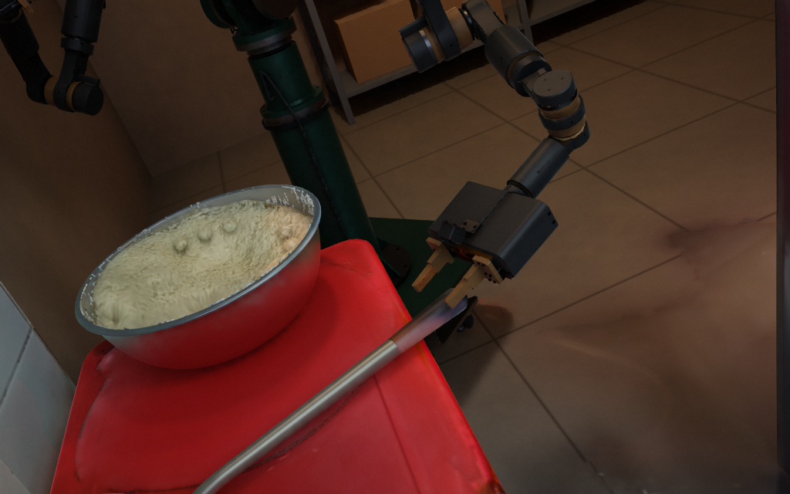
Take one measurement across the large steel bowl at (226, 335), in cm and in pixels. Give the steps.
True span ≈ 29.1 cm
Edge pixels: (101, 334), (318, 230)
Span in pixels = √((318 - 101)² + (334 - 230)²) = 241 px
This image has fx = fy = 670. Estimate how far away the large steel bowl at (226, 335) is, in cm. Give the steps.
Depth = focal length · true span / span in pixels = 670 · 29.1 / 241 = 80.9 cm
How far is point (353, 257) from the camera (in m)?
1.038
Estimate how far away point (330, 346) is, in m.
0.859
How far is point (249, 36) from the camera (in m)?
1.231
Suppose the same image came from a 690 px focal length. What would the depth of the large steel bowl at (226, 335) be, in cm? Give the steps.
Depth = focal length · true span / span in pixels = 690 · 29.1 / 241 = 83.3 cm
